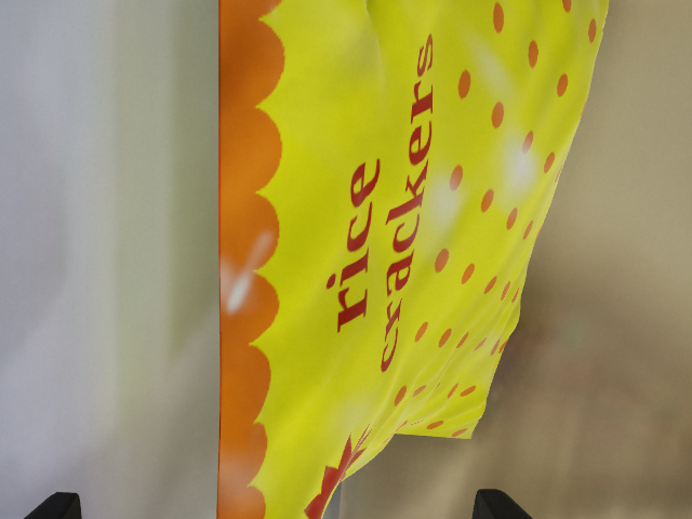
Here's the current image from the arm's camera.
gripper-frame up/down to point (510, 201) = 1.1 centimeters up.
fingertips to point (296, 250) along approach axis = 2.5 centimeters.
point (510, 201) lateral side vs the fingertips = Right.
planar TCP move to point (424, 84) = 2.1 centimeters right and 4.1 centimeters up.
